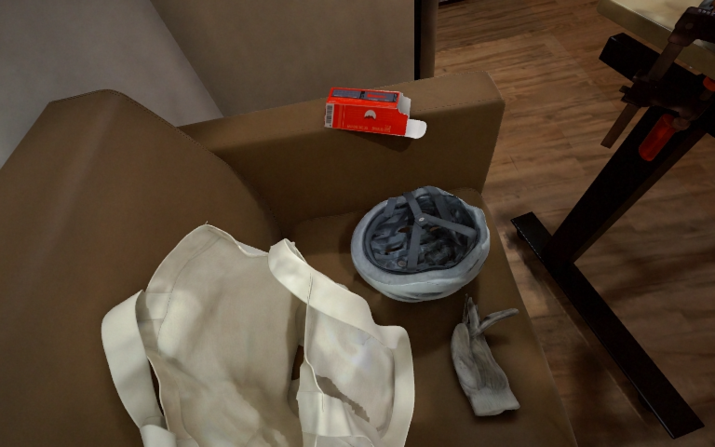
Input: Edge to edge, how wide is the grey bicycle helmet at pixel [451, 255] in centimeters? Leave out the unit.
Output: 24.6
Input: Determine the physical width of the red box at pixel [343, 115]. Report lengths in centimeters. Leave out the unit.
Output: 7.6
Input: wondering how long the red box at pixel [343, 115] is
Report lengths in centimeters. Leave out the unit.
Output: 15.0
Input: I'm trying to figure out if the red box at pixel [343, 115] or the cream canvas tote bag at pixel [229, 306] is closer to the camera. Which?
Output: cream canvas tote bag
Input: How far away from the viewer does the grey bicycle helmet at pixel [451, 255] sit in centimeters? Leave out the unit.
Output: 60.7
